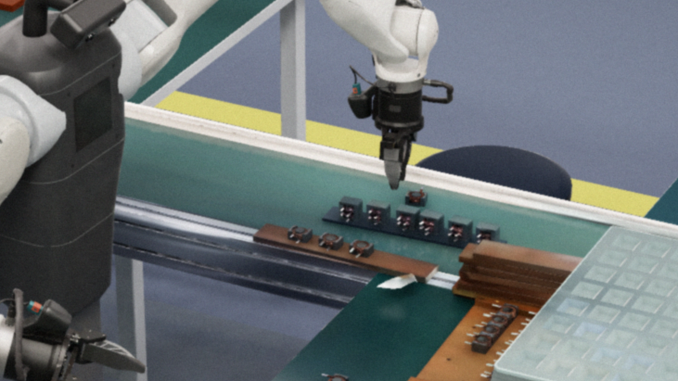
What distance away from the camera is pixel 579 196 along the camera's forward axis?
6.152 meters

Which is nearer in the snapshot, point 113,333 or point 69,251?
point 69,251

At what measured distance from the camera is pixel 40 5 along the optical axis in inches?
149.71

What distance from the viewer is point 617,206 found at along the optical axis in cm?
611.3

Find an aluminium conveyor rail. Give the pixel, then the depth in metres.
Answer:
(199, 238), 4.448 metres

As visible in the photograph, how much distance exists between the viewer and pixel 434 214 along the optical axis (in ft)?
14.438

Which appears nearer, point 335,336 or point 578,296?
point 578,296

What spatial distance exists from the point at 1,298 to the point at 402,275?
64.4cm

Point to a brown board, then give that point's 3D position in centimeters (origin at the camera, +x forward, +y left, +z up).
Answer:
[519,297], at (418.6, -27.4, -16.1)

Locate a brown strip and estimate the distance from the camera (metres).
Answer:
(395, 266), 4.305 metres

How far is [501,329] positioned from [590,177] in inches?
85.26

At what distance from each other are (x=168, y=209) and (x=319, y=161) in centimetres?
29.7

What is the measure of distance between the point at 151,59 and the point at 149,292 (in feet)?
6.070

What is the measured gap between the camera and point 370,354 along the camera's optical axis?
161.07 inches

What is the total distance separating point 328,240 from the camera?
14.280ft

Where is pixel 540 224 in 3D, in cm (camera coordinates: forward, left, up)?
(445.0, -32.4, -5.5)

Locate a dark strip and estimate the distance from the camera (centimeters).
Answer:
(417, 235), 440.3 centimeters

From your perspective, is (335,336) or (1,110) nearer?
(1,110)

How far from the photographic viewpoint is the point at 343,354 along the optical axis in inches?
161.07

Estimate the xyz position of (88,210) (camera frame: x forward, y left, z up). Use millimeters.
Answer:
(3912, 354, -29)

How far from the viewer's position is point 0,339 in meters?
3.438
